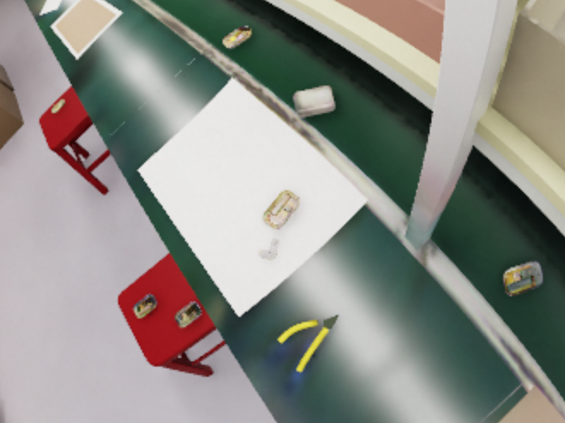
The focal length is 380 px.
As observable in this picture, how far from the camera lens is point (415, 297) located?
699 mm

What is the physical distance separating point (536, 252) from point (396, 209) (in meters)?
0.314

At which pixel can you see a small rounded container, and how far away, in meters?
(273, 213), 0.808 meters

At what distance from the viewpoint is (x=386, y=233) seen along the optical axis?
752 mm

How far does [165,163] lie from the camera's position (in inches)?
36.69

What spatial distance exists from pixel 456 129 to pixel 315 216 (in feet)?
1.609

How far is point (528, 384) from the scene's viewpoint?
58.9 centimetres

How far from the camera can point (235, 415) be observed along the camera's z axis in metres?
1.383

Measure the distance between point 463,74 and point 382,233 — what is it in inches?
20.52

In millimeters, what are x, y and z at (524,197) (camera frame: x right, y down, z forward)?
(510, -16, 700)

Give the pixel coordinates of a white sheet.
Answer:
(259, 154)

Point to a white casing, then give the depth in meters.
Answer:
(312, 105), 0.857 meters

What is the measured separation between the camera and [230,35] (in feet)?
3.342

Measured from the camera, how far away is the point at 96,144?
6.663 feet

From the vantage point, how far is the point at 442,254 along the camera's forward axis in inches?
28.02

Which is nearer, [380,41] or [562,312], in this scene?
[380,41]

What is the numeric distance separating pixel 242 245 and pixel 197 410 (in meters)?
0.989

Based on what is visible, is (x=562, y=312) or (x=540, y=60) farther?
(x=562, y=312)

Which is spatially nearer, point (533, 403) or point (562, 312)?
point (533, 403)

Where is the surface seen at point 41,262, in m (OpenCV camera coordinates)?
(-1.334, 0.320, 1.854)
